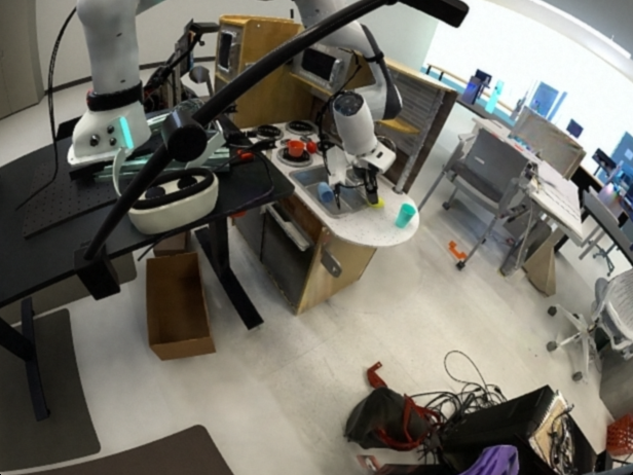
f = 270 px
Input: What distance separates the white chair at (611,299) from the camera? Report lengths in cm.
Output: 92.0 centimetres
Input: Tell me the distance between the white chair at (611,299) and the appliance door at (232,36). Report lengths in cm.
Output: 239.3 centimetres
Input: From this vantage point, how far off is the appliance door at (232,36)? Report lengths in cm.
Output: 79.9 centimetres
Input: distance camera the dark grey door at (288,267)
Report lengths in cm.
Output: 106.3 centimetres
